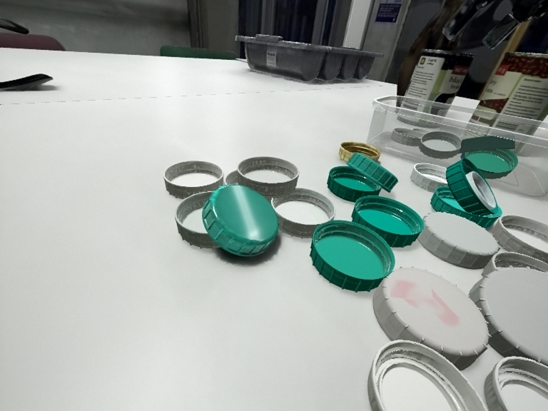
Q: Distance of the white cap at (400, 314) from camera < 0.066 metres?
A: no
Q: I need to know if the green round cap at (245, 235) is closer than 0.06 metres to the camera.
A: no
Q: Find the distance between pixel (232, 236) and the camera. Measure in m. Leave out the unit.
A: 0.108
